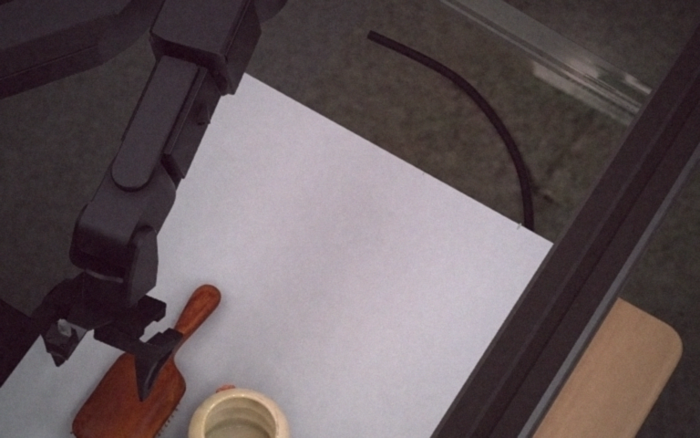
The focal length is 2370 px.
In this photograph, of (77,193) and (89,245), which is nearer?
(89,245)

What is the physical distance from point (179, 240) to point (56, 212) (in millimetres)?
845

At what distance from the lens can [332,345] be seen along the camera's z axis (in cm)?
260.2

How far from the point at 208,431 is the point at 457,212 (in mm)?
393

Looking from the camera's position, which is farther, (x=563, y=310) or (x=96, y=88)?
(x=96, y=88)

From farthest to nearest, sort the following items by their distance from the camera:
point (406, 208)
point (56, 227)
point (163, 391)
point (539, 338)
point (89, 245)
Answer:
point (56, 227)
point (406, 208)
point (163, 391)
point (89, 245)
point (539, 338)

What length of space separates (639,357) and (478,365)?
4.859 ft

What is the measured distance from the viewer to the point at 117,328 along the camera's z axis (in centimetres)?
238.7

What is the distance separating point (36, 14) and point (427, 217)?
528 mm

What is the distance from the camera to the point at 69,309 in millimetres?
2406

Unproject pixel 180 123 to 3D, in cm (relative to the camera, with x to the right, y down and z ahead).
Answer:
(-17.1, -9.6, 237.9)

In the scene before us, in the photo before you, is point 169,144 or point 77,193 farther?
point 77,193

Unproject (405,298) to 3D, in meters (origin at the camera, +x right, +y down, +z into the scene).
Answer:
(0.061, 0.089, 2.635)

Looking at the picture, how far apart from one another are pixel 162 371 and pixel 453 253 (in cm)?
36.6

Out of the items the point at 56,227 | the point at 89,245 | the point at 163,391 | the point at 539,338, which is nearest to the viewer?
the point at 539,338

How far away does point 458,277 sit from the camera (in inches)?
104.43

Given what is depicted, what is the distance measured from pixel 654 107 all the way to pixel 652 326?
1420 mm

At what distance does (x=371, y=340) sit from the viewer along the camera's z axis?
8.557ft

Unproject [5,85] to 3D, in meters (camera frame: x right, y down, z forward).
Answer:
(-0.354, -0.137, 2.439)

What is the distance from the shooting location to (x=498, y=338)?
3.923 feet

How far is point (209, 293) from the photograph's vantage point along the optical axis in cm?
259.9

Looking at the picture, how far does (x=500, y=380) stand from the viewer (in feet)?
3.89

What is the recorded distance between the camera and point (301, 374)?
2583mm
